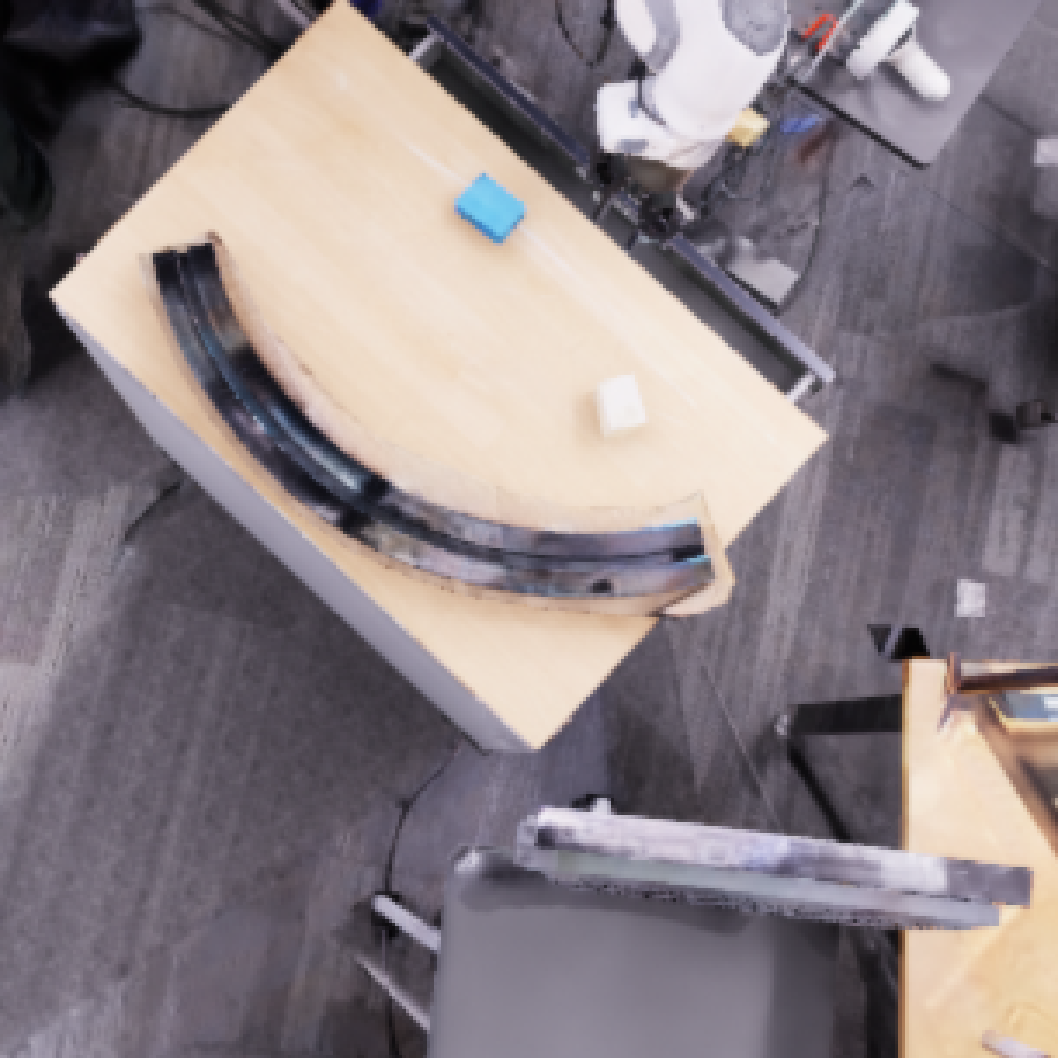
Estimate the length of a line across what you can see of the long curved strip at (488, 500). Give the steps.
Real size ≈ 61.4 cm
Edge pixels: (160, 325), (698, 613)
Size in the image = √((698 - 160)² + (613 - 325)²) = 610 px
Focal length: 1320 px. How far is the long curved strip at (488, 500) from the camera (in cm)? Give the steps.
Distance from the camera = focal length × real size / size in the image = 1320 × 61.4 / 610 = 132.9 cm
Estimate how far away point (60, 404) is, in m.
2.292
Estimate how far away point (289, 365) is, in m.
1.348
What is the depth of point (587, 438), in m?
1.397
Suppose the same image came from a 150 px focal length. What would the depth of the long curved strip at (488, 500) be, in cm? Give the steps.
Distance from the camera = focal length × real size / size in the image = 150 × 61.4 / 610 = 15.1 cm
